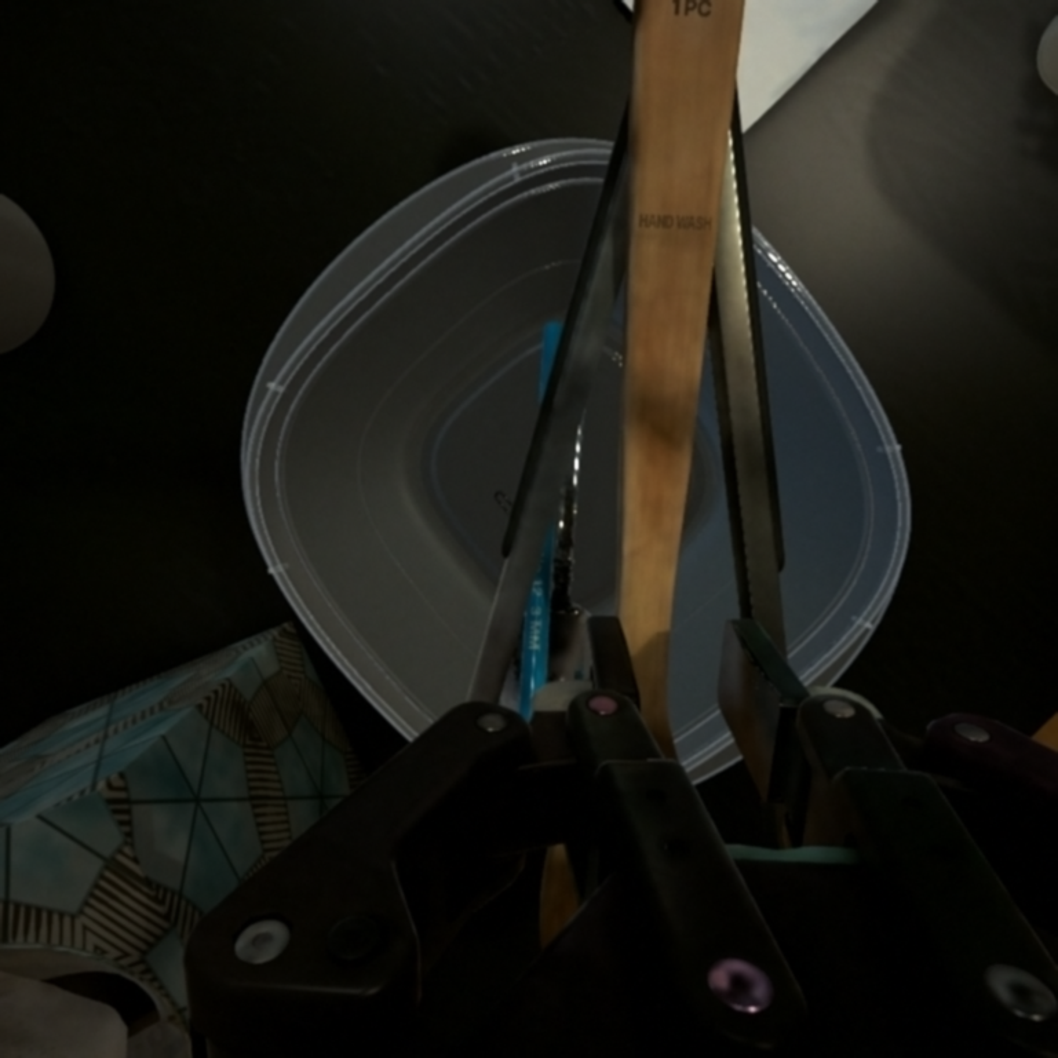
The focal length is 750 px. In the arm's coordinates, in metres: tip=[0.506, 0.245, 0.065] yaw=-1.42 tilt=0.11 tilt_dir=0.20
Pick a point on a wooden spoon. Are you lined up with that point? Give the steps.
Wooden spoon: at (671, 222)
Where the gripper would land: (652, 632)
Gap right in the image ~ -0.003 m
Gap up in the image ~ 0.095 m
Image right, in the arm's axes = (cos(yaw), sin(yaw)) = (cos(-1.42), sin(-1.42)) = (0.150, -0.989)
Image up, in the arm's axes = (-sin(yaw), cos(yaw)) = (0.989, 0.150)
Move = gap right * image right + gap up * image up = -0.003 * (0.150, -0.989) + 0.095 * (0.989, 0.150) = (0.094, 0.017) m
Target = tip + move = (0.506, 0.245) + (0.094, 0.017) = (0.600, 0.262) m
Distance to move = sqrt(0.094**2 + 0.017**2) = 0.096 m
Lined up (within 0.02 m)? 0.096 >= 0.02, so no
